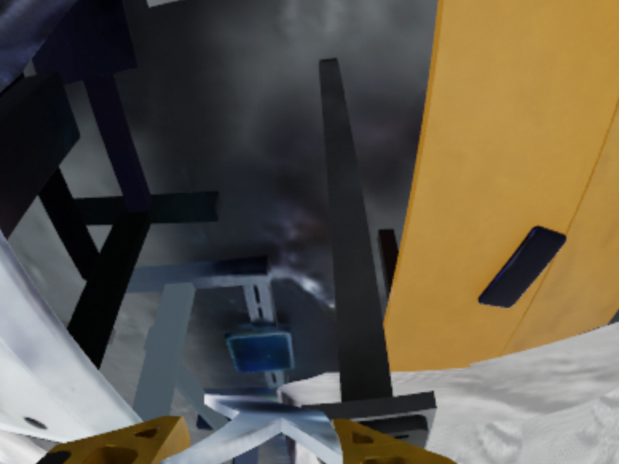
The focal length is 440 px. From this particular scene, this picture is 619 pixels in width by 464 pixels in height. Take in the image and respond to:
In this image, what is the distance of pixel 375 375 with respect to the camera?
350 mm

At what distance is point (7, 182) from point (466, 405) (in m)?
0.583

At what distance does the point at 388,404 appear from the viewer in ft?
0.804

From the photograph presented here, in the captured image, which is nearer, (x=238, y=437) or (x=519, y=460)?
(x=238, y=437)

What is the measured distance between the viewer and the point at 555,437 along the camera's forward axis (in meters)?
0.424

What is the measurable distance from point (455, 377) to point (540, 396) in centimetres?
21.8

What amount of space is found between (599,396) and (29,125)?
26.93 inches

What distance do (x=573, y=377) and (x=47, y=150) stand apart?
0.739 meters

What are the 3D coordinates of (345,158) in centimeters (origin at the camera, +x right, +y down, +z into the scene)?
(4.9, -10.0, 58.7)

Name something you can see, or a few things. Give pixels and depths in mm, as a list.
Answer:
- black smartphone (532, 255): 613 mm

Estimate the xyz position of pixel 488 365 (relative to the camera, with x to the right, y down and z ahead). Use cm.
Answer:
(32.9, 25.6, 74.0)

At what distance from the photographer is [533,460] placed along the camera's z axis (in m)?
0.426

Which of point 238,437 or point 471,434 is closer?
point 238,437

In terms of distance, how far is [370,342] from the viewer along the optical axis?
0.375 meters

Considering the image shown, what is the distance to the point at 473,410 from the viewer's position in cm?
50.5

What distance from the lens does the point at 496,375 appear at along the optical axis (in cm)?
67.9

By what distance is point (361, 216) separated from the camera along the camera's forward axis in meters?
0.497
